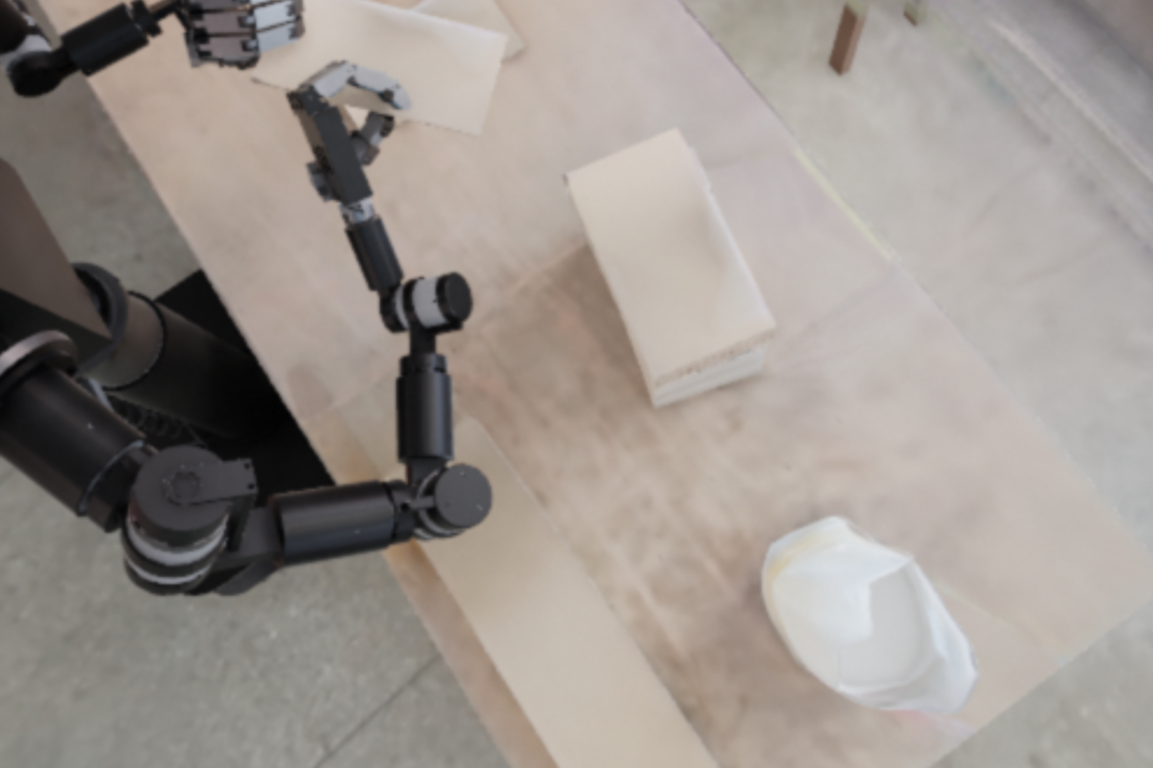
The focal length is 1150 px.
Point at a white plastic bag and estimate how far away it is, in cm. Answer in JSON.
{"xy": [830, 592], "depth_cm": 145.1}
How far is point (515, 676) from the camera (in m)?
1.619
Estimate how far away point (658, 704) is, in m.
1.597
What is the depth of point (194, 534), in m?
1.113
